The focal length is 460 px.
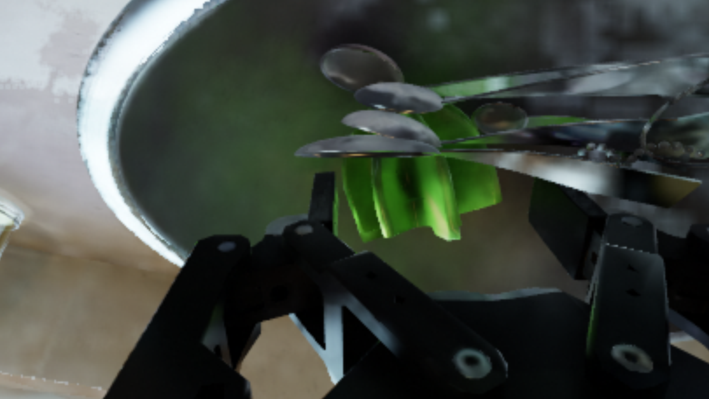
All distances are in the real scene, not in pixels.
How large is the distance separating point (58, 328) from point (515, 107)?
428 millimetres

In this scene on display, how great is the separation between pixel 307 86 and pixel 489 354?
12.6 centimetres

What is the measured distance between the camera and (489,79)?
0.448 feet

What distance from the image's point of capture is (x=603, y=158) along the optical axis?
177 millimetres

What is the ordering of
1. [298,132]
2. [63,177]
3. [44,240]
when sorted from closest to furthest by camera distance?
[298,132] < [63,177] < [44,240]

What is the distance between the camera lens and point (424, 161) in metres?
0.157

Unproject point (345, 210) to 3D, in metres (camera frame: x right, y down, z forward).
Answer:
(-0.004, 0.005, 0.210)

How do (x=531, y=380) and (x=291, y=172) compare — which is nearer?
(x=531, y=380)

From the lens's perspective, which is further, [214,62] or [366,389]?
[214,62]

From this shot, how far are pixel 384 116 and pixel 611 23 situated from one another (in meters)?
0.076

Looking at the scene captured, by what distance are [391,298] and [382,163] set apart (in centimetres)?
7.7

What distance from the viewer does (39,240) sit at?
410 mm

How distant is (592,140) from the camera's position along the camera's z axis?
0.420 ft

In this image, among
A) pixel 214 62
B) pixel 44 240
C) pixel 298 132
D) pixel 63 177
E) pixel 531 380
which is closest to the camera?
pixel 531 380

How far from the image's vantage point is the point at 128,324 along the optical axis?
1.381 feet

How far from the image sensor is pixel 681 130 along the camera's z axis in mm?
114

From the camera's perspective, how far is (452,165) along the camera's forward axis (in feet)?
0.542

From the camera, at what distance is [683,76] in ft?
0.334

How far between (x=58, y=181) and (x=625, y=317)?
32.5 centimetres

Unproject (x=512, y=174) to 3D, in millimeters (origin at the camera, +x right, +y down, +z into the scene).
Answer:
(70, -12, 201)

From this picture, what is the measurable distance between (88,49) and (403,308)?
17.6cm

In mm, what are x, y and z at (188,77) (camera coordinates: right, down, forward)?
(-45, -33, 124)

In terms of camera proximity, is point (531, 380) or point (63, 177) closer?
point (531, 380)
